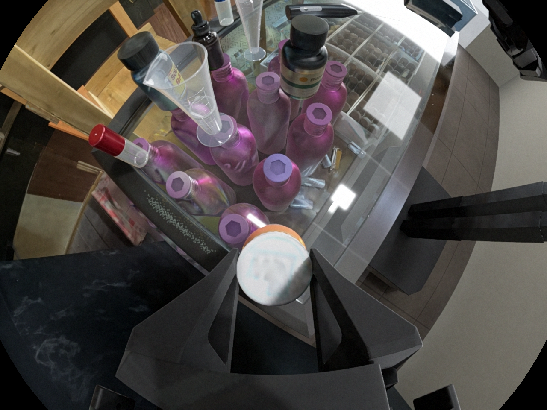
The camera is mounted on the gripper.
Which of the tall plastic measuring cylinder at (x=254, y=13) and the plastic measuring beaker at (x=189, y=64) is the camera farther from? -> The tall plastic measuring cylinder.
How far from the camera would you say the dark bottle at (x=306, y=74) is? -> 192 mm.
I'd like the distance from the camera to the spot at (x=450, y=119). -> 1200 mm.
How much is the distance from the spot at (x=450, y=119) to the plastic measuring beaker at (x=189, y=64)? -> 1951 mm.
